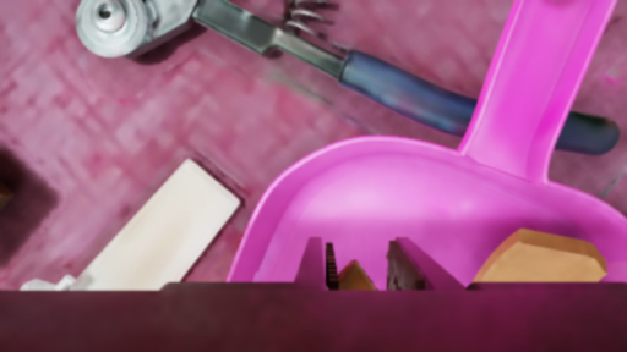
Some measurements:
Measured from the camera, the blue-handled wheeled nippers seen at (129, 18) is 16.8 centimetres away.
Measured from the camera, the surface at (556, 199) is 17.2 centimetres away.
Measured from the camera, the surface at (421, 312) is 6.5 centimetres away.
Measured from the camera, the surface at (501, 146) is 16.4 centimetres away.
Measured from the camera, the surface at (153, 122) is 18.8 centimetres away.
Measured from the camera, the surface at (250, 20) is 17.6 centimetres away.
